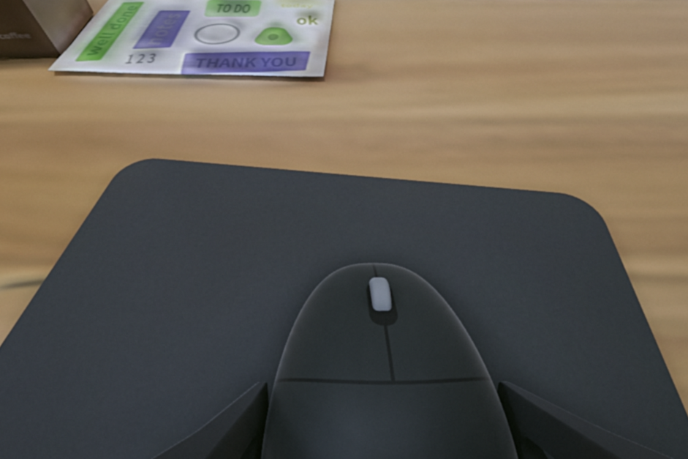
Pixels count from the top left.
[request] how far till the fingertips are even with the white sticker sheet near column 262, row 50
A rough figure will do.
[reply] Still 7 inches.
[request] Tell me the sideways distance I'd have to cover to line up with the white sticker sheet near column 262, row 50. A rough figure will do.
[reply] From here, 3 inches left.
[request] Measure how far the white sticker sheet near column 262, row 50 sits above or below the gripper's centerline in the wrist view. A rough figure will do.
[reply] 6 inches up relative to the gripper axis.
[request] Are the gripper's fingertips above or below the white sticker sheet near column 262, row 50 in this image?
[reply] The gripper's fingertips appear below the white sticker sheet near column 262, row 50 in the image.
